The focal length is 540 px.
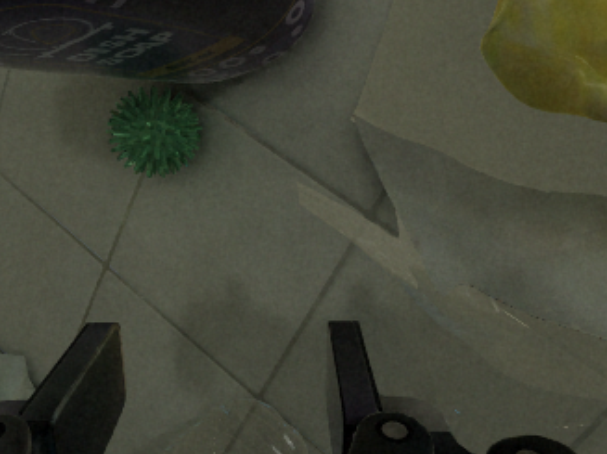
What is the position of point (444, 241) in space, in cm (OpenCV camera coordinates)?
(4.9, 0.5, 19.2)

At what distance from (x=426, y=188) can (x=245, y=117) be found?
0.089 m

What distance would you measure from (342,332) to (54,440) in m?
0.059

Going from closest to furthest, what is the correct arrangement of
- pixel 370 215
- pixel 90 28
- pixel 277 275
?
pixel 90 28
pixel 370 215
pixel 277 275

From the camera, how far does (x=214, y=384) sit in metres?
0.281

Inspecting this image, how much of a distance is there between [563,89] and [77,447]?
0.515ft

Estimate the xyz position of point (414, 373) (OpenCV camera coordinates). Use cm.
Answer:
(4.7, 6.1, 23.1)

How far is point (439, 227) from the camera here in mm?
195

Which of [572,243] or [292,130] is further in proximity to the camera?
[292,130]

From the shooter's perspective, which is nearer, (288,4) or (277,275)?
(288,4)

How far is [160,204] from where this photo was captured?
27.5 centimetres

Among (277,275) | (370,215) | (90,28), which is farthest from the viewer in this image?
(277,275)

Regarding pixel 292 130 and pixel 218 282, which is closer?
pixel 292 130

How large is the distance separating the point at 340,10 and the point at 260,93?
0.162 ft

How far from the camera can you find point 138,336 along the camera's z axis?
0.299 metres

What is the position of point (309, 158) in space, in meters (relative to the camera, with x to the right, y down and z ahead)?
(0.002, -0.030, 0.234)

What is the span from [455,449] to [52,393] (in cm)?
7.0

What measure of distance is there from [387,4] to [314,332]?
0.468 ft

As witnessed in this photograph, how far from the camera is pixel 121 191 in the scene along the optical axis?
0.285 m

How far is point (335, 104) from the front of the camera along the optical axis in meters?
0.224

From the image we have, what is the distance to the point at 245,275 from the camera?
0.260m

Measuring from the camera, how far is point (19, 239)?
0.328 m

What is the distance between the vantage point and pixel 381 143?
0.213 metres
